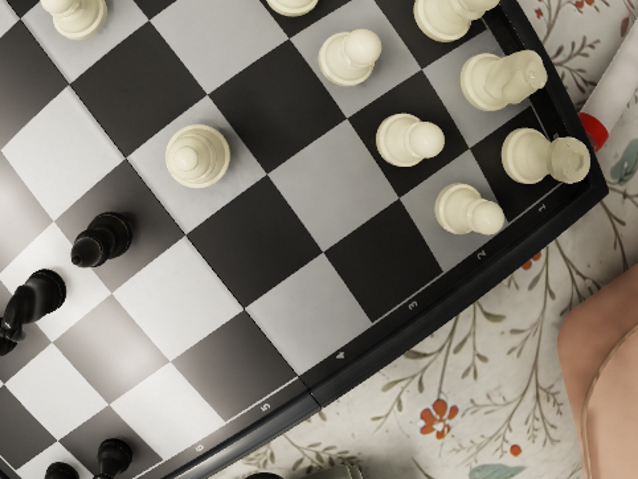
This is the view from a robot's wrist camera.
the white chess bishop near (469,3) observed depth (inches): 4.1
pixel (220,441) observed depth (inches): 5.7
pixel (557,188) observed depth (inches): 5.8
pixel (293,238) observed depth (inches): 5.3
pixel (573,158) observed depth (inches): 4.6
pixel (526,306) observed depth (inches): 7.0
